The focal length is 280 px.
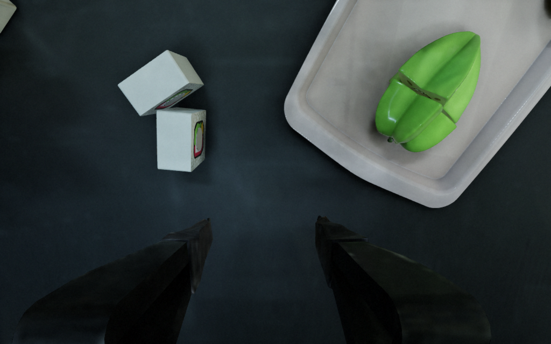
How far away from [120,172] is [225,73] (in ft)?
0.366

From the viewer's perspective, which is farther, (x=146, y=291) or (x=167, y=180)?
(x=167, y=180)

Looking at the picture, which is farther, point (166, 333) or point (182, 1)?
point (182, 1)

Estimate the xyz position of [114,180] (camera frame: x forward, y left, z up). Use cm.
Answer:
(22.1, 12.6, -0.7)

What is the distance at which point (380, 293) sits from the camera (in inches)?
2.86

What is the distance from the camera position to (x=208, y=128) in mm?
210

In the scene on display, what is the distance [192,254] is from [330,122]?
0.137 metres

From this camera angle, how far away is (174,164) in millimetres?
178

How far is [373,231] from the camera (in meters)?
0.233

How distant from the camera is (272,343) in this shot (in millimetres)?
264

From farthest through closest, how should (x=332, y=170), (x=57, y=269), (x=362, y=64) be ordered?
(x=57, y=269) → (x=332, y=170) → (x=362, y=64)

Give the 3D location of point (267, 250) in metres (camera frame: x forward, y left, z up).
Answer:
(0.238, 0.007, -0.066)

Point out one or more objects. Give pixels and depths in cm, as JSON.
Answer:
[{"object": "green starfruit", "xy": [425, 124], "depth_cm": 16.4}, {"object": "small white block", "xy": [177, 142], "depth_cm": 17.4}]

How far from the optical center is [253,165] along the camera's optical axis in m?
0.218

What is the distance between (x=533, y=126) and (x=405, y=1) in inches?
5.28

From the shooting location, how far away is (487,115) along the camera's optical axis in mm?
205

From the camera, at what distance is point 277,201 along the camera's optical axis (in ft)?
0.741

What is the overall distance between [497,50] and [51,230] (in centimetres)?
36.3
